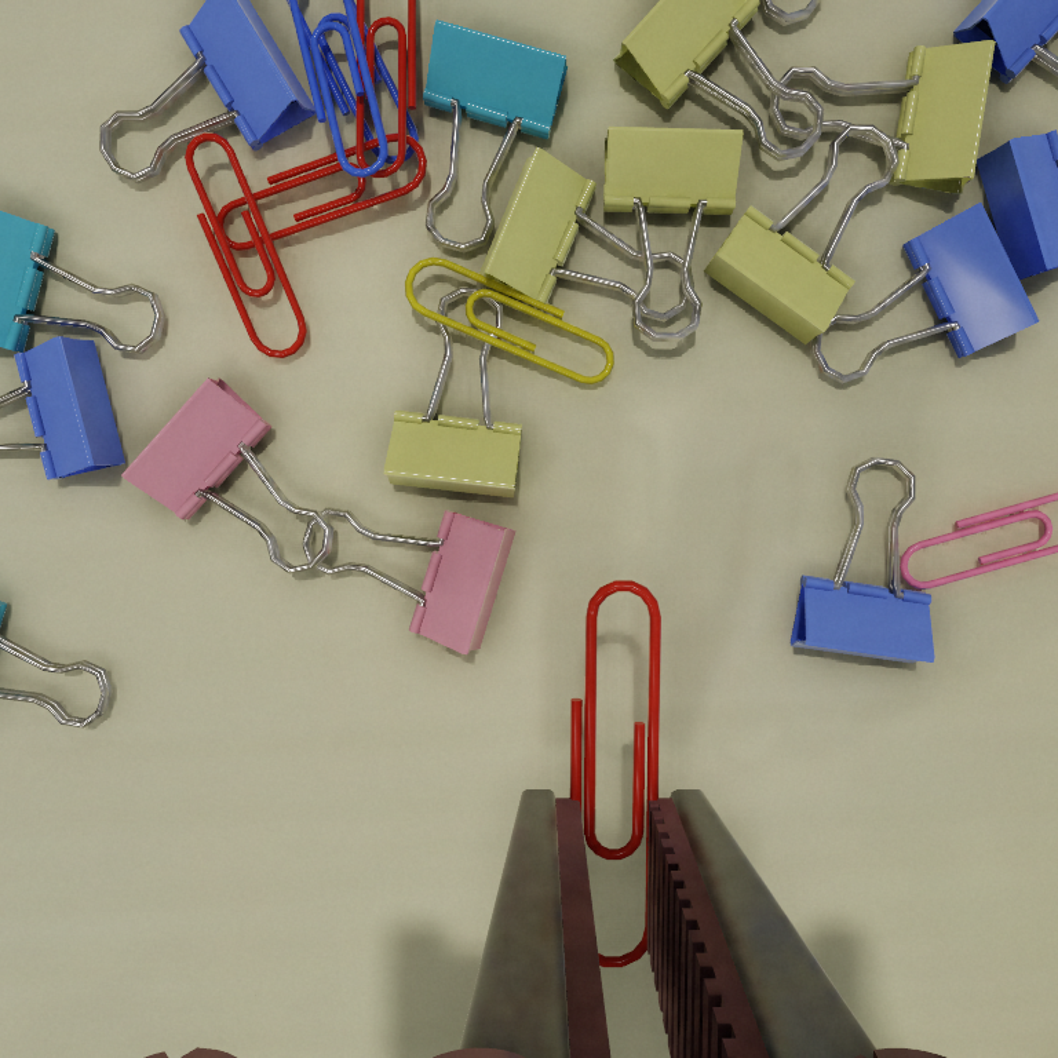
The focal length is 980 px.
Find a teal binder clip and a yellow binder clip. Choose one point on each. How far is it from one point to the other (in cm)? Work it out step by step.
Teal binder clip: at (462, 77), depth ≈ 14.3 cm
Yellow binder clip: at (701, 157), depth ≈ 14.1 cm
Offset across the image ≈ 3.7 cm
Depth offset = 14.3 - 14.1 = 0.2 cm
Total distance = √(offset across the image² + depth offset²) = √(3.7² + 0.2²) = 3.7 cm
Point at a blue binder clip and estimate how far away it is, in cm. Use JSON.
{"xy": [76, 387], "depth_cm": 14.3}
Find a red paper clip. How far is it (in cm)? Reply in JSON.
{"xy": [637, 787], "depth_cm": 12.1}
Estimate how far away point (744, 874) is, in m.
0.099
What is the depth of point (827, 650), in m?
0.152
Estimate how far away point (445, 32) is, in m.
0.139
